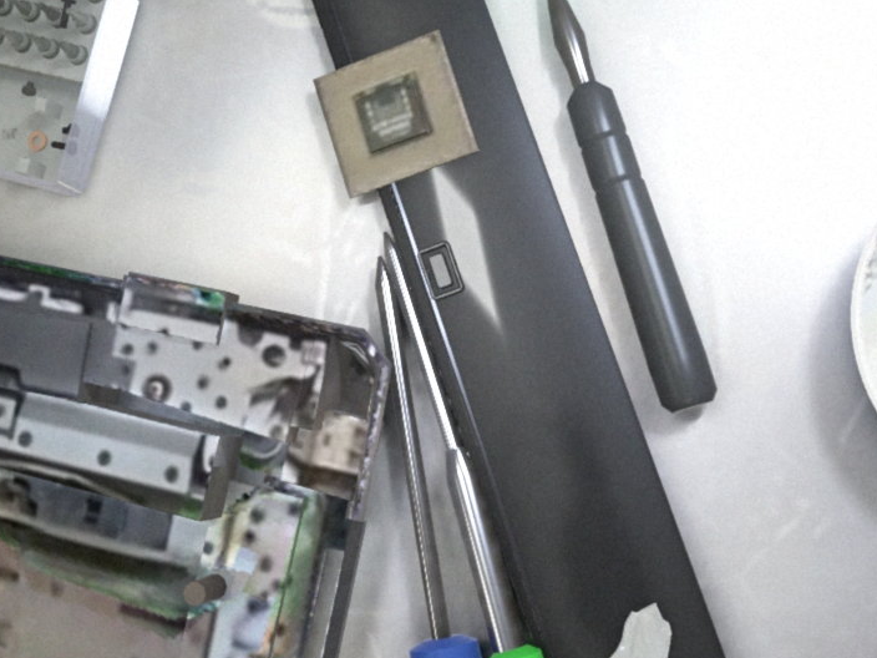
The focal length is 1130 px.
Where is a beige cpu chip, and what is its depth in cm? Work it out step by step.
Location: (402, 138)
Endpoints: (330, 137), (458, 90)
Size in pixels = sqrt((458 - 330)^2 + (137 - 90)^2) = 136 px
True size ≈ 3.5 cm
Depth = focal length * true size / size in pixels = 1130 * 3.5 / 136 = 29.1 cm
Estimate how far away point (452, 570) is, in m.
0.286
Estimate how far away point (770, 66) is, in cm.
27.8
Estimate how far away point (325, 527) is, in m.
0.292
